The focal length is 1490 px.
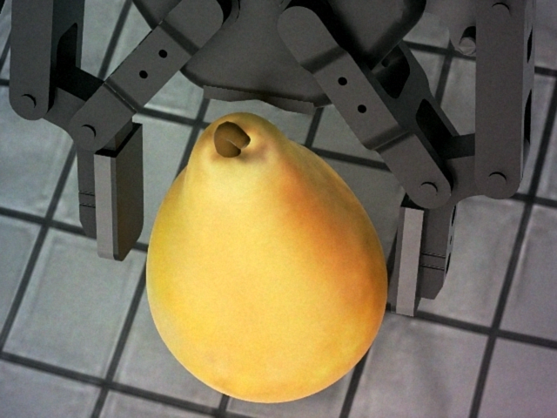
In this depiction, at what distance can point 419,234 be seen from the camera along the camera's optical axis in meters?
0.41

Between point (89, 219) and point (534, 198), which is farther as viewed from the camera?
point (534, 198)

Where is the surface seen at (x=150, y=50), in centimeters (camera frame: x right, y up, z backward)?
(-3.4, 4.2, -39.5)

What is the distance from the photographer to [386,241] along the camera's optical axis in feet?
1.57

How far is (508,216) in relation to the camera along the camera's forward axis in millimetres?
474

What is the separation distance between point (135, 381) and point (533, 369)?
0.12m

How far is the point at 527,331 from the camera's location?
455 millimetres

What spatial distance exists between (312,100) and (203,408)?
0.384 feet

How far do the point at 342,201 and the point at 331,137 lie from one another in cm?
8.1

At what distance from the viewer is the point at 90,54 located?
1.698ft

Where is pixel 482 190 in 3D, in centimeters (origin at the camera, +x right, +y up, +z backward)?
(5.4, 0.5, -39.4)

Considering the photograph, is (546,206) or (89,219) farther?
(546,206)

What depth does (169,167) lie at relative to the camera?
0.50 metres

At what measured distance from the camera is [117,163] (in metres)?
0.42

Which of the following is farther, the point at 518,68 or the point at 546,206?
the point at 546,206

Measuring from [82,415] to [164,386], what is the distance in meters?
0.03

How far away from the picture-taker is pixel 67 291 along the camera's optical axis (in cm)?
48.4
